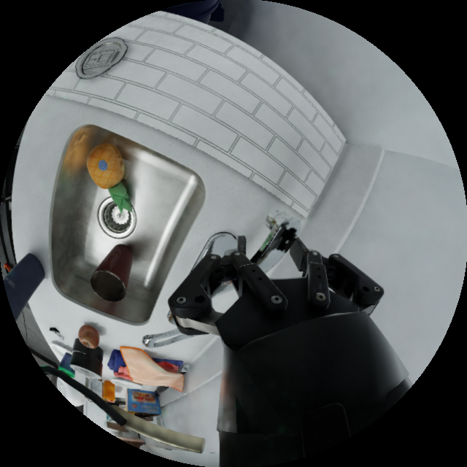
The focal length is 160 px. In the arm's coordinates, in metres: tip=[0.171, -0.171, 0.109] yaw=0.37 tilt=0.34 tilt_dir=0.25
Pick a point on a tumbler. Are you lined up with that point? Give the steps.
Tumbler: pixel (118, 273)
Spot straight below the gripper: (236, 213)
Error right in the picture: about -0.243 m
Error up in the picture: about -0.104 m
Picture right, in the arm's axes = (cos(yaw), sin(yaw)) = (cos(0.37), sin(0.37)) = (0.932, 0.362)
Picture up, in the arm's axes = (-sin(yaw), cos(yaw)) = (-0.362, 0.932)
Move = error right * picture right + error up * picture up = -0.243 * (0.932, 0.362) + (-0.104) * (-0.362, 0.932) = (-0.189, -0.185) m
Target = tip + move = (0.171, -0.171) + (-0.189, -0.185) = (-0.018, -0.356) m
Distance to move = sqrt((-0.189)^2 + (-0.185)^2) = 0.264 m
Lined up (within 0.02 m)? 0.264 >= 0.02, so no
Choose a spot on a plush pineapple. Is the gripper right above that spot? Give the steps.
Plush pineapple: pixel (107, 176)
Spot straight below the gripper: (236, 213)
Error right in the picture: about -0.237 m
Error up in the picture: about 0.082 m
Picture right, in the arm's axes = (cos(yaw), sin(yaw)) = (cos(0.37), sin(0.37)) = (0.932, 0.362)
Picture up, in the arm's axes = (-sin(yaw), cos(yaw)) = (-0.362, 0.932)
Move = error right * picture right + error up * picture up = -0.237 * (0.932, 0.362) + 0.082 * (-0.362, 0.932) = (-0.251, -0.009) m
Target = tip + move = (0.171, -0.171) + (-0.251, -0.009) = (-0.080, -0.180) m
Distance to move = sqrt((-0.251)^2 + (-0.009)^2) = 0.251 m
Lined up (within 0.02 m)? 0.251 >= 0.02, so no
